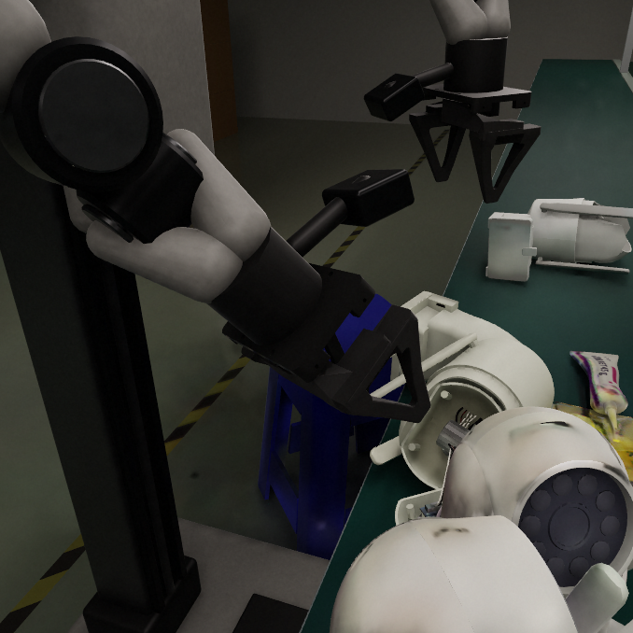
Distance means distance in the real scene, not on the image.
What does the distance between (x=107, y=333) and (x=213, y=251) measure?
1.532 feet

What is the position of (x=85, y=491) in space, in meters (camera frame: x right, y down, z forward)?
(-0.330, 0.250, 0.863)

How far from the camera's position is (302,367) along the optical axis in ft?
1.049

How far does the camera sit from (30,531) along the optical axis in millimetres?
1481

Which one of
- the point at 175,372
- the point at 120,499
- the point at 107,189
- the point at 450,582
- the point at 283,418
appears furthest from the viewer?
the point at 175,372

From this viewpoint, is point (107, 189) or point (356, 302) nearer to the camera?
point (107, 189)

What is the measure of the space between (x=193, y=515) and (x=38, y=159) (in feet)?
4.575

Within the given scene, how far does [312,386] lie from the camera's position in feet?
1.098

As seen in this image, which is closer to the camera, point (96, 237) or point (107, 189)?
point (107, 189)

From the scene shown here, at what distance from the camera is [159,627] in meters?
0.960

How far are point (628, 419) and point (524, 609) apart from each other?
1.483 feet

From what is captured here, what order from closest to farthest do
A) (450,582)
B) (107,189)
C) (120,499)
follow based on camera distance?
(450,582)
(107,189)
(120,499)

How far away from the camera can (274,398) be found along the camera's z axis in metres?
1.400

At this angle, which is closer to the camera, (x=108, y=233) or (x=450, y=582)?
(x=450, y=582)

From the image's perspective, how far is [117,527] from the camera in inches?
34.45

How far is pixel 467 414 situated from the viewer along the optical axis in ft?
1.696

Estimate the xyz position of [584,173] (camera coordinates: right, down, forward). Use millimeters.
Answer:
(629, -336, 1430)

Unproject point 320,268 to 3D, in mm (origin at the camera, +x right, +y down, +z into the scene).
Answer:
(2, -29, 366)

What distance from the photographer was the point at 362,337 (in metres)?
0.336

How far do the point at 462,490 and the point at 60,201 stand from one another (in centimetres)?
54.5

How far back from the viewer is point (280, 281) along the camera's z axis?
1.079 ft

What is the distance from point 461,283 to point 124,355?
484mm

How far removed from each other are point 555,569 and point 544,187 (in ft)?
3.950
